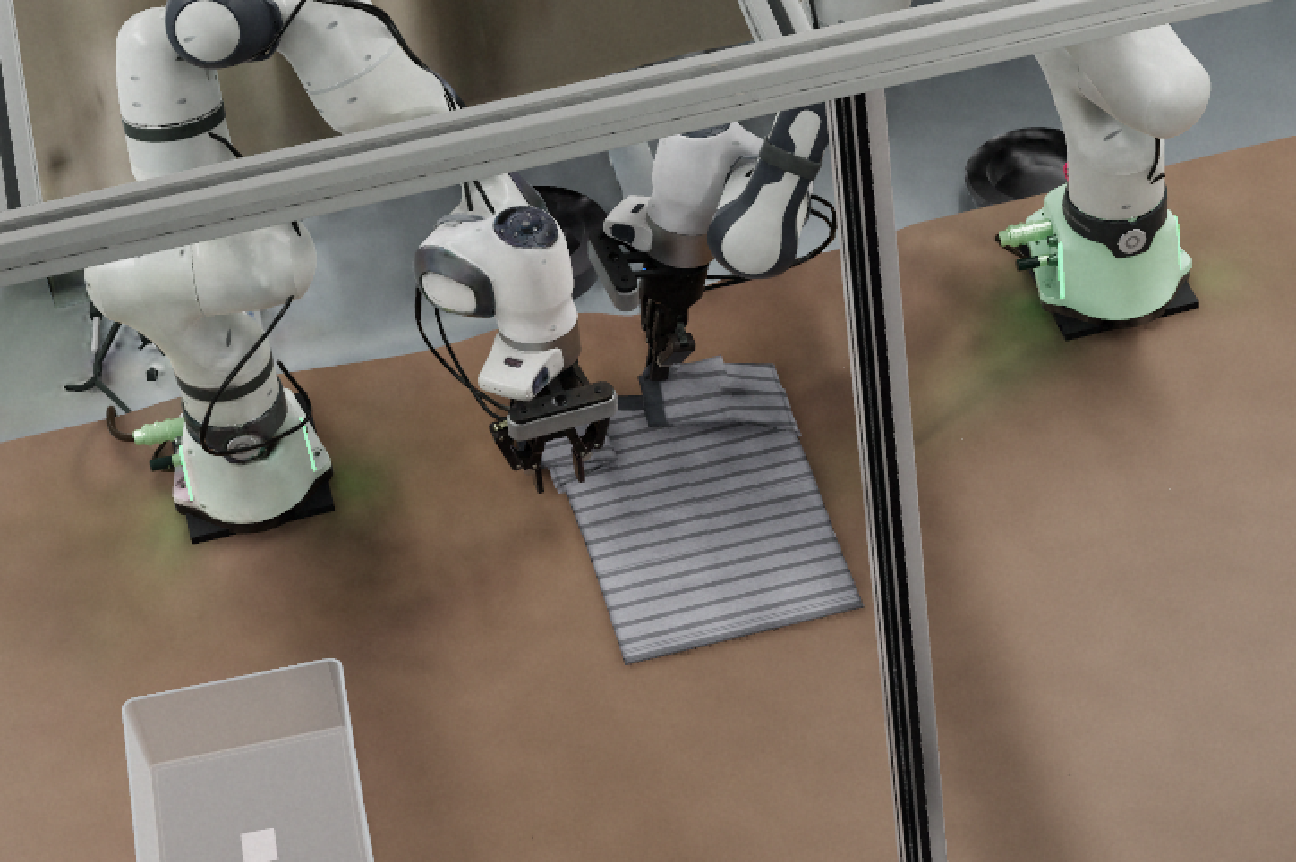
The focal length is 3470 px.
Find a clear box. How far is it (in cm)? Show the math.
Pixel: (235, 775)
Edge pixels: (134, 838), (363, 801)
Size in pixels = √((363 − 134)² + (838 − 801)²) = 232 px
Actual size ≈ 25.1 cm
Distance = focal length × actual size ÷ size in pixels = 3470 × 25.1 ÷ 232 = 375.4 cm
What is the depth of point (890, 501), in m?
2.905
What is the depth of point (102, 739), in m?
3.818
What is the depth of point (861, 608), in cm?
382.5
